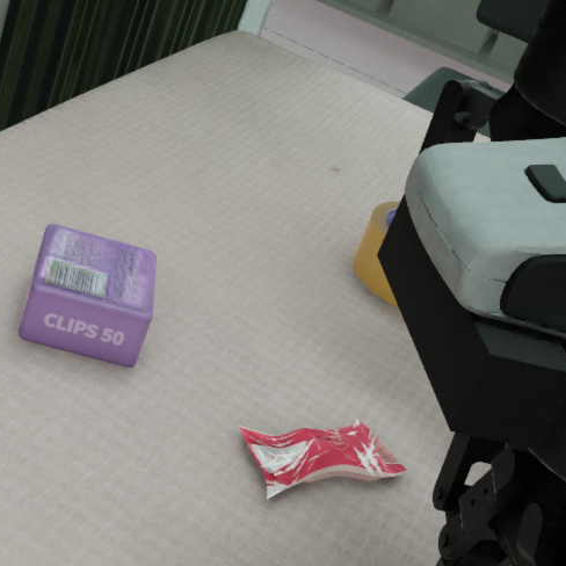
1. The purple box seen at (x=99, y=290): how wide? Tell me briefly.
Measured across, the purple box seen at (x=99, y=290) comes to 6.7 cm.
